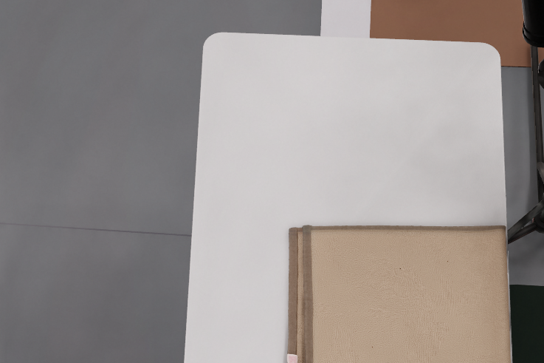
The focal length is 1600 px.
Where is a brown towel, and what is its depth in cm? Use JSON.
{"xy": [455, 340], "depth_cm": 291.9}
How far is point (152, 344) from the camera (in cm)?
374.1
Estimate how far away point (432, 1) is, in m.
4.21
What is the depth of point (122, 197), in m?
3.91
